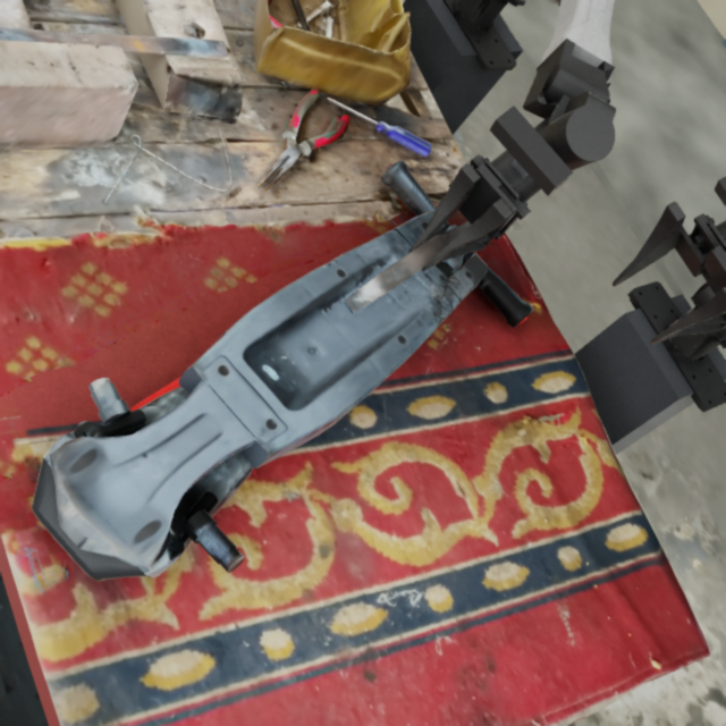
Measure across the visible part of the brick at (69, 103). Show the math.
True size ≈ 11.3 cm
Edge pixels: (69, 43), (69, 147)
Size in pixels = 147 − 43 = 104 px
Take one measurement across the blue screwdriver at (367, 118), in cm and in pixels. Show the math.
True size ≈ 15.3 cm
Edge pixels: (328, 97), (429, 151)
Size in pixels = √((429 − 328)² + (151 − 97)²) = 115 px
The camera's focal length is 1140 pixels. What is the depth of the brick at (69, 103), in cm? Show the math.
Distance from the camera = focal length × true size / size in pixels = 1140 × 11.3 / 104 = 123.9 cm
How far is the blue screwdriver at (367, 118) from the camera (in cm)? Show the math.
Distance from the camera = focal length × true size / size in pixels = 1140 × 15.3 / 115 = 151.7 cm
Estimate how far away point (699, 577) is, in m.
2.505
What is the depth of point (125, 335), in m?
1.167
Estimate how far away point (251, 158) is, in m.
1.379
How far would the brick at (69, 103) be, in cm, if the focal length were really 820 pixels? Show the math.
Distance from the camera = focal length × true size / size in pixels = 820 × 11.3 / 104 = 89.1 cm
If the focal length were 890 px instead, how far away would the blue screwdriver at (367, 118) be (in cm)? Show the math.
Distance from the camera = focal length × true size / size in pixels = 890 × 15.3 / 115 = 118.4 cm
